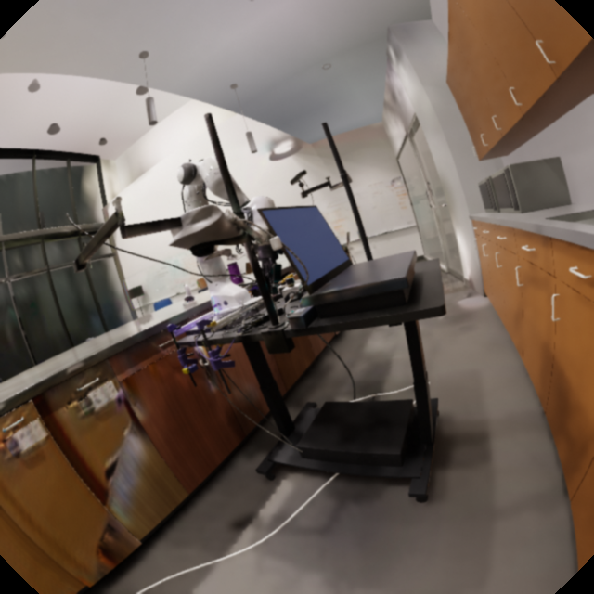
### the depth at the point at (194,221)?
54.1 centimetres

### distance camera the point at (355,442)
102.4 centimetres

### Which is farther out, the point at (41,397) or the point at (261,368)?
the point at (261,368)

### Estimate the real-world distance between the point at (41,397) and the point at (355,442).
126.5 centimetres

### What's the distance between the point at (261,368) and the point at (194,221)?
88.5 centimetres

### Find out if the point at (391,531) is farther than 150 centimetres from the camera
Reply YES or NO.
NO

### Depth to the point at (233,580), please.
59.4 centimetres

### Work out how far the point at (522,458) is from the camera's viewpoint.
70.6 centimetres

